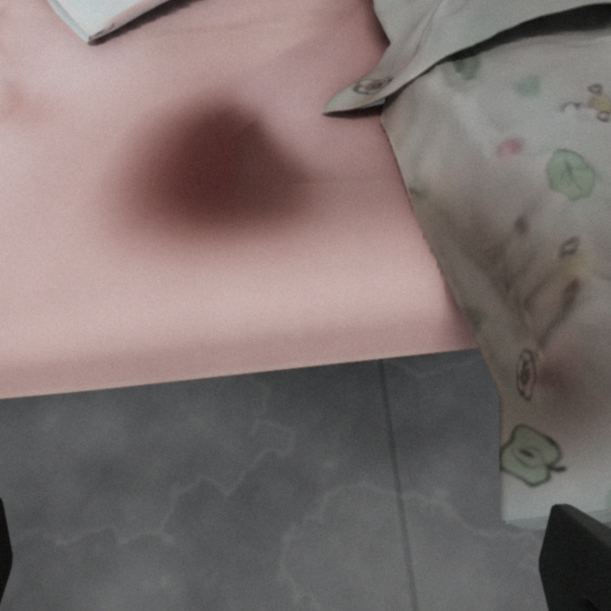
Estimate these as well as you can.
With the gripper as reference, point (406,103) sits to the right.
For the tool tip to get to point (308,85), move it 7 mm to the right, 50 mm up and 220 mm forward.
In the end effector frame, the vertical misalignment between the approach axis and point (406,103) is 47 mm up.
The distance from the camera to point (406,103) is 257 mm.
